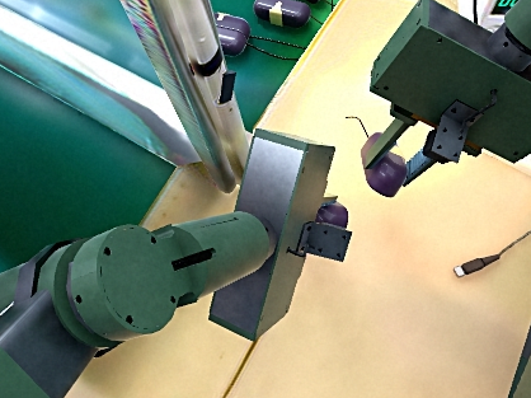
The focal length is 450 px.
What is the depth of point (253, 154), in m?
0.321
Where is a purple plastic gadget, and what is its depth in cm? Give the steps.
Position in the image: (283, 8)
Opposite edges: (254, 4), (309, 18)
Span in pixels = √((309 − 254)² + (18 − 4)²) = 57 px
Physical span ≈ 9.9 cm
Depth = focal length × physical span ÷ span in pixels = 450 × 9.9 ÷ 57 = 78.2 cm
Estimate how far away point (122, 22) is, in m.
0.830
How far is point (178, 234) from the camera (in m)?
0.234
